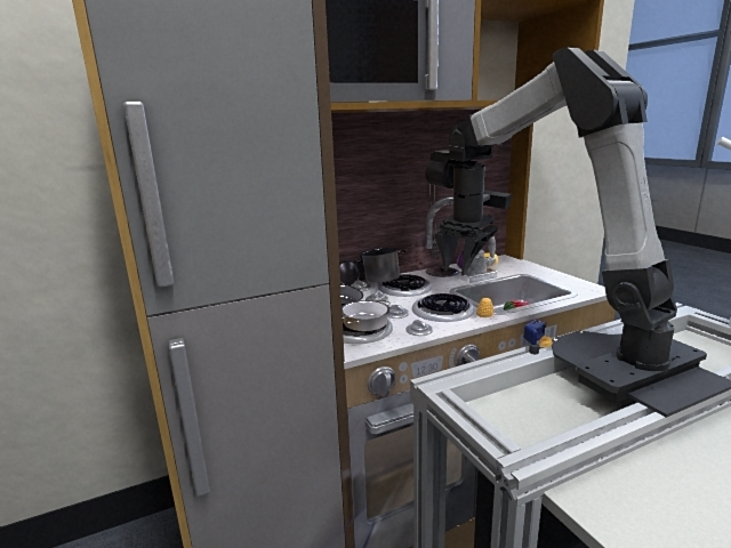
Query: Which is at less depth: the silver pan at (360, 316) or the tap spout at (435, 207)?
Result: Of the silver pan at (360, 316) and the tap spout at (435, 207), the camera is closer to the silver pan.
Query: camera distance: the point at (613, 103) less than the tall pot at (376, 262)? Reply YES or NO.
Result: YES
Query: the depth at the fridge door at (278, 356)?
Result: The distance between the lens and the fridge door at (278, 356) is 733 mm.
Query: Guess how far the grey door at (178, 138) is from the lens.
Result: From where the picture was taken, the grey door at (178, 138) is about 590 mm away.
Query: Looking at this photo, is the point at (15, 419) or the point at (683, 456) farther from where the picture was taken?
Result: When the point at (15, 419) and the point at (683, 456) are compared by camera distance, the farther is the point at (15, 419).
